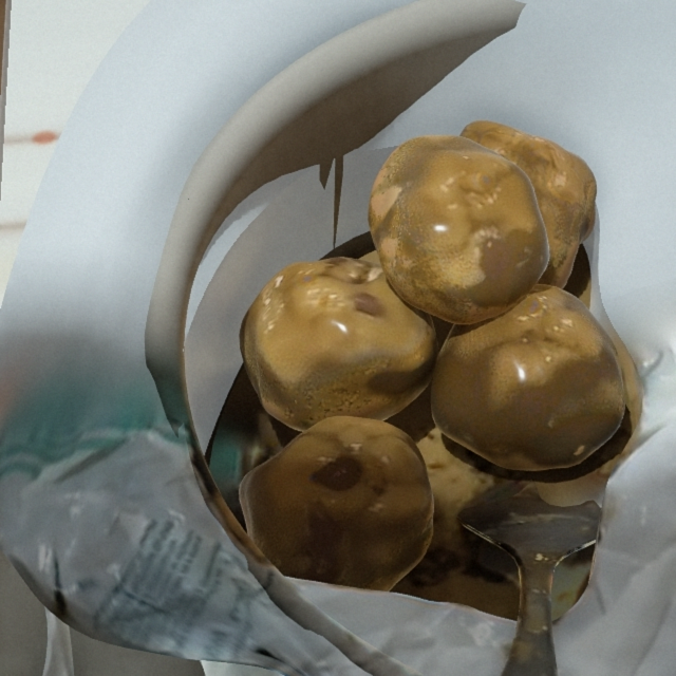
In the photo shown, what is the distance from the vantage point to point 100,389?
1.323 feet

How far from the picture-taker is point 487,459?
1.566ft

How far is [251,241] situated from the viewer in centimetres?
47.8

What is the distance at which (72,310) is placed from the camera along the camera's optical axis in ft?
1.357

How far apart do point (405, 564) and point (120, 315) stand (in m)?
0.085

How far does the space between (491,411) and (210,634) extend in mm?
113

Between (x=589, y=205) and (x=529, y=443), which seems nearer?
(x=529, y=443)

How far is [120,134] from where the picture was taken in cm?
44.6

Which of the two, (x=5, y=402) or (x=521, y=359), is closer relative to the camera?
(x=5, y=402)

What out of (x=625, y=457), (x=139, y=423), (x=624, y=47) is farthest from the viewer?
(x=624, y=47)

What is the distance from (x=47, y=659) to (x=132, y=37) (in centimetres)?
14.8

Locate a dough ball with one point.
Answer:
(436,214)

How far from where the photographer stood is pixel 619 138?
1.642 feet

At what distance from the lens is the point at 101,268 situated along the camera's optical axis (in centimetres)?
42.2

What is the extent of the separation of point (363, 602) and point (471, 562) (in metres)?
0.070

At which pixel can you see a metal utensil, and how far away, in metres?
(529, 539), 0.441 metres

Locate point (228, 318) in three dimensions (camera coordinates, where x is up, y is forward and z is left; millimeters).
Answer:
(5, 480, 27)

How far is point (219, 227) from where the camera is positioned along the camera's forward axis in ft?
1.505

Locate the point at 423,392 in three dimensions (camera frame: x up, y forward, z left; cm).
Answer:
(-1.4, 49.7, -2.1)
